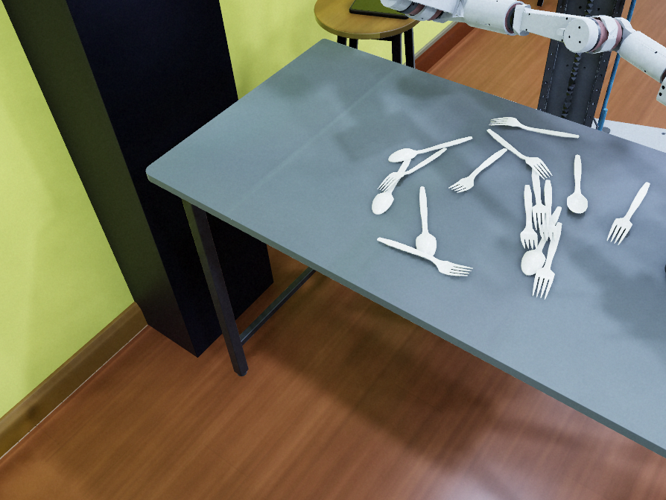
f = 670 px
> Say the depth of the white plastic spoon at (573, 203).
3.8 feet.
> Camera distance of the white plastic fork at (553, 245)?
3.6 feet.
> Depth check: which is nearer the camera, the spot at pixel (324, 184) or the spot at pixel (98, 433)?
The spot at pixel (324, 184).
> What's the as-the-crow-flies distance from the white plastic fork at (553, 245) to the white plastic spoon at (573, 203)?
0.4 feet.
